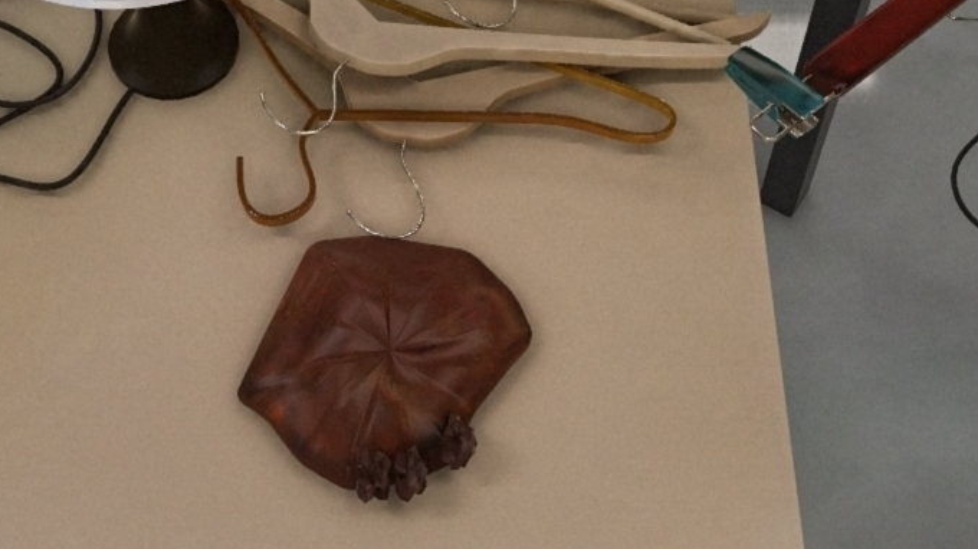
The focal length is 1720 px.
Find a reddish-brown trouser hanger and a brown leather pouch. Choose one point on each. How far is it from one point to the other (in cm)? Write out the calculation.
Reddish-brown trouser hanger: pixel (765, 76), depth ≈ 100.3 cm
Brown leather pouch: pixel (373, 367), depth ≈ 100.5 cm
Difference in the image plane ≈ 28.6 cm
Depth difference = 100.5 - 100.3 = 0.2 cm
Distance = sqrt(difference in the image plane^2 + depth difference^2) = sqrt(28.6^2 + 0.2^2) = 28.6 cm
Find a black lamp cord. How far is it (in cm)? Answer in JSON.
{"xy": [46, 97], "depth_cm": 115.5}
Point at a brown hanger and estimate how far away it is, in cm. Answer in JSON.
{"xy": [617, 132], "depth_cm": 110.8}
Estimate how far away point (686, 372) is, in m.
1.03
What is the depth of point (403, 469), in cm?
97.1
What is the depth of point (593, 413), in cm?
102.0
